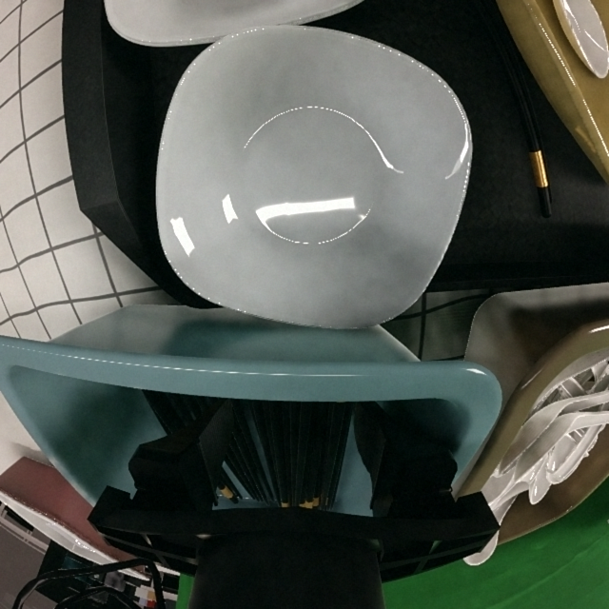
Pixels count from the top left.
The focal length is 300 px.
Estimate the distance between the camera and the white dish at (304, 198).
Depth: 132 mm.

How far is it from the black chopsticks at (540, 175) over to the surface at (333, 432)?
I get 190 mm.

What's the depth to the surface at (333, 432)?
I'd estimate 168 mm.

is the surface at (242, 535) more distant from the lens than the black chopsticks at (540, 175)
no

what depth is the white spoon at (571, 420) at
Looks like 119 mm.

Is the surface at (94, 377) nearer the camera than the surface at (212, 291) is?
yes

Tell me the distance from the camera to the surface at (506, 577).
Around 179 mm.

